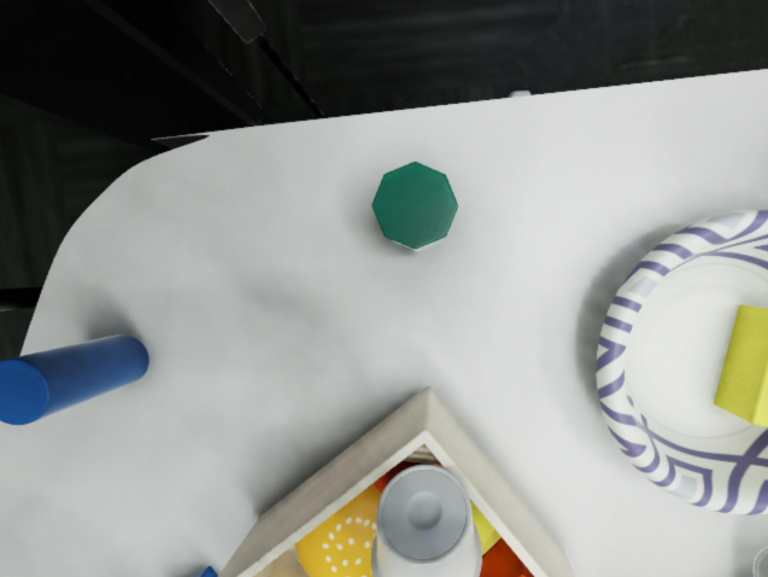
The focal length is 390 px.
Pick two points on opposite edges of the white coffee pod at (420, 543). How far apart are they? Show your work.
Physical span ≈ 5.0 cm
Endpoints: (372, 543), (481, 543)
Span in pixels = 481 - 372 = 109 px
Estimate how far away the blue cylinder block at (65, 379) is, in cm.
17.9
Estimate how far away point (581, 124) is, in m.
0.216
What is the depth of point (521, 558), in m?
0.169
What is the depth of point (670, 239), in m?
0.186
